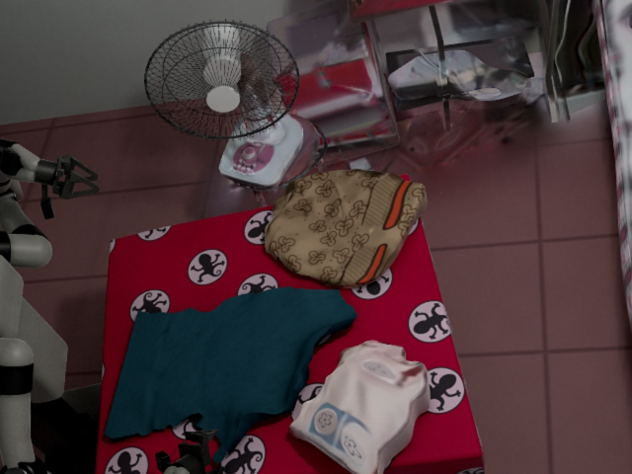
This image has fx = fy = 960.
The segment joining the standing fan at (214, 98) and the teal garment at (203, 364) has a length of 2.3 feet.
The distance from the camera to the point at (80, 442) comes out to 8.8 feet.
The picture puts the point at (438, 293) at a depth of 7.8 feet.
